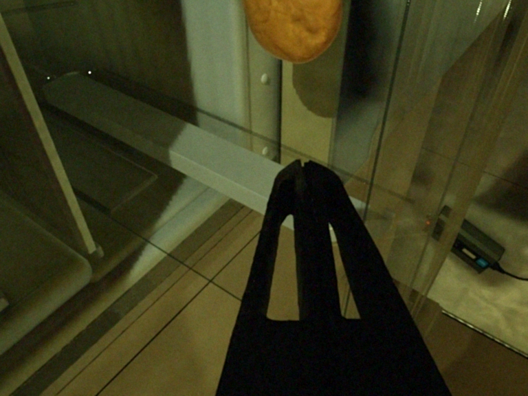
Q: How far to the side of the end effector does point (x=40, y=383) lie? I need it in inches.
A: left 6.8
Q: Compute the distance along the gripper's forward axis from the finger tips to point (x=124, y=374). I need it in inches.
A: 5.2
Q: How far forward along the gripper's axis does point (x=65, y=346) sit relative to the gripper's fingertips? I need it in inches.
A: 3.3
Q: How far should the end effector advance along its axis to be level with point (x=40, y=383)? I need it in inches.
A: 2.4
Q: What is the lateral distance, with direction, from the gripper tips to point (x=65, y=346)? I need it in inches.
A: left 6.2
